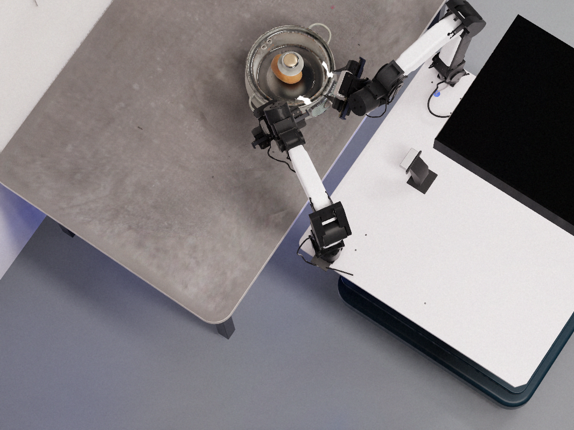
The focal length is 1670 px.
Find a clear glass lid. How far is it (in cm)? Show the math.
Location: (295, 60)
Edges: (248, 54), (333, 77)
Apparent size = sqrt((333 - 248)^2 + (77 - 54)^2) = 88 px
Real size: about 23.7 cm
Distance = focal length * real size / apparent size = 1670 * 23.7 / 88 = 449.8 cm
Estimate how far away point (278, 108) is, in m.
4.19
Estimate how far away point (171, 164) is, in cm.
454.2
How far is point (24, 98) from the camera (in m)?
4.48
